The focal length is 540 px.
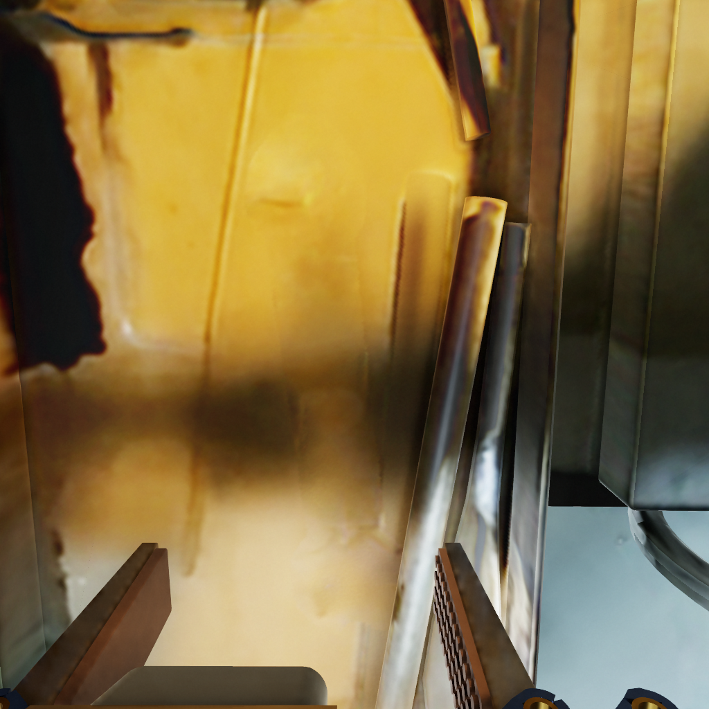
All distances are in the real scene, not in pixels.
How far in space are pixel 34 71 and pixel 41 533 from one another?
0.155 m

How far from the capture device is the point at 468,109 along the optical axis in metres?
0.163

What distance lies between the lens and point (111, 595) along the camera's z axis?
12.9 cm

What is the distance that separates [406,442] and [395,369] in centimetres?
2.6

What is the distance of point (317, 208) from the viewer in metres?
0.175

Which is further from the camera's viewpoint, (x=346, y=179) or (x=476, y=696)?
(x=346, y=179)

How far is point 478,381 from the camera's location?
0.605ft

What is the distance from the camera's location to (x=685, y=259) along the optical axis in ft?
0.621

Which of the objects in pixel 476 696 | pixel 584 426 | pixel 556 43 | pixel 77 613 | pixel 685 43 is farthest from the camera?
pixel 584 426

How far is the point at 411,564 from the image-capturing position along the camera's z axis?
182 millimetres

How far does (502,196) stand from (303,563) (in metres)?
0.144

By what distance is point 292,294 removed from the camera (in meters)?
0.180

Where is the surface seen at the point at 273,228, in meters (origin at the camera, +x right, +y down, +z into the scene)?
(-0.026, -0.041, 0.176)

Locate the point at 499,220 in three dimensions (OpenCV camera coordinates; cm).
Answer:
(4.4, -4.1, 16.4)

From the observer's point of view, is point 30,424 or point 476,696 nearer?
point 476,696

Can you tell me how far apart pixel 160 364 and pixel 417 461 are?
0.309 feet

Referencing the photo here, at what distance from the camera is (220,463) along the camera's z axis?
0.189m
